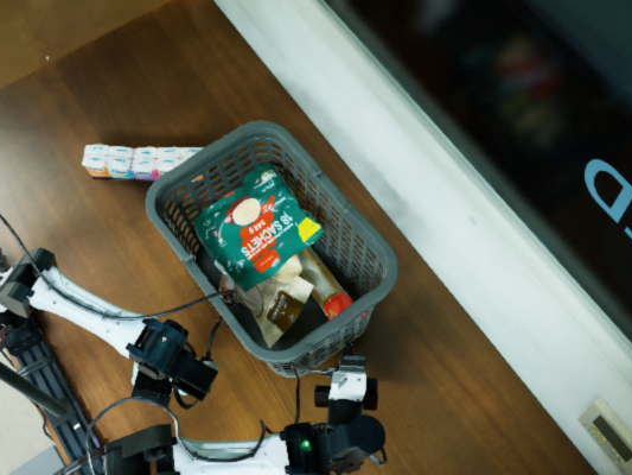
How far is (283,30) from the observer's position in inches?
67.75

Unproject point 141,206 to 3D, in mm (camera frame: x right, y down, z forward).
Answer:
(-382, -69, 1820)

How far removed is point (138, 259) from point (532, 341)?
0.833 meters

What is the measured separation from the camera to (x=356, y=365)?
4.113 ft

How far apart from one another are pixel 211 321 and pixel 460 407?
527 mm

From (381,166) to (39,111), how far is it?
847mm

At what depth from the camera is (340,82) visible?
159.2cm

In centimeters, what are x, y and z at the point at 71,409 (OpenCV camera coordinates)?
(-46.9, 32.9, 159.5)

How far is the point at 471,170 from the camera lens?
4.483 feet

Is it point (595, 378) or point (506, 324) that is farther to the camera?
point (506, 324)

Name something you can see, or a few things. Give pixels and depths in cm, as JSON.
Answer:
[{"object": "green bag", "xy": [273, 235], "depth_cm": 154.9}, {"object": "dark grey plastic basket", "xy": [306, 342], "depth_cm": 136.3}]

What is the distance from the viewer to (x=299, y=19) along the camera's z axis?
1.605 metres

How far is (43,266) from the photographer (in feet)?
4.213

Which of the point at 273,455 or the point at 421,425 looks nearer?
the point at 273,455

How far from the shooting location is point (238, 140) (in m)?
1.565

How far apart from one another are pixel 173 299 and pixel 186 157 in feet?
1.016

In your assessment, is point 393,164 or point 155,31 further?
point 155,31

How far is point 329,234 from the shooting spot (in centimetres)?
162.6
